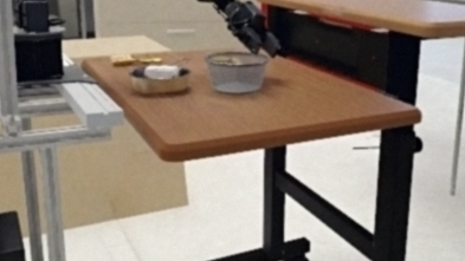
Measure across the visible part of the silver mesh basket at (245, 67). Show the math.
Actual span ~ 9.4 cm
Opposite edges: (208, 73), (264, 73)
Span in pixels = 264 - 208 = 56 px
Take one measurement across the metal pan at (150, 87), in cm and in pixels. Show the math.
Actual span ~ 9.2 cm
Opposite edges: (132, 82), (188, 77)
Span in pixels = sqrt((188 - 132)**2 + (82 - 77)**2) = 56 px
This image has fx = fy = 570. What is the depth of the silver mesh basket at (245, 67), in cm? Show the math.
Depth = focal length * actual span / span in pixels = 570 * 9.4 / 56 = 95.7 cm
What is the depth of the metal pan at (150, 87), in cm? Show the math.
Depth = focal length * actual span / span in pixels = 570 * 9.2 / 56 = 93.6 cm
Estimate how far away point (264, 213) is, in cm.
145.9
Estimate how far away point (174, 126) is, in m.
0.782
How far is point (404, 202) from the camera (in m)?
0.991
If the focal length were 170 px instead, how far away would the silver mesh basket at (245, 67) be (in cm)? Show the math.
Depth = focal length * actual span / span in pixels = 170 * 9.4 / 56 = 28.5 cm
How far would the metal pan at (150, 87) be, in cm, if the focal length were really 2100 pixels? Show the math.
Depth = focal length * actual span / span in pixels = 2100 * 9.2 / 56 = 345.0 cm
